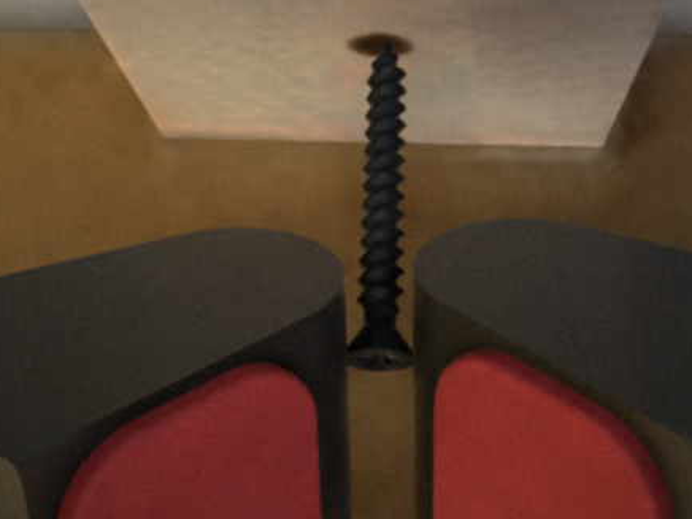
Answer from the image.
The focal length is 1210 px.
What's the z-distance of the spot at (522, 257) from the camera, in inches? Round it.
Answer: 5 in
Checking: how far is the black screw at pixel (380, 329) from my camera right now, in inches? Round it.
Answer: 5 in
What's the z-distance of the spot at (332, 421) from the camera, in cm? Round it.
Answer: 13 cm
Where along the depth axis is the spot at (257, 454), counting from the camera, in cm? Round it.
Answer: 12 cm
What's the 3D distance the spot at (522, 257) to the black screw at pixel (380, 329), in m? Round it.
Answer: 0.02 m
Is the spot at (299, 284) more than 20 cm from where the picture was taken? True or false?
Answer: false
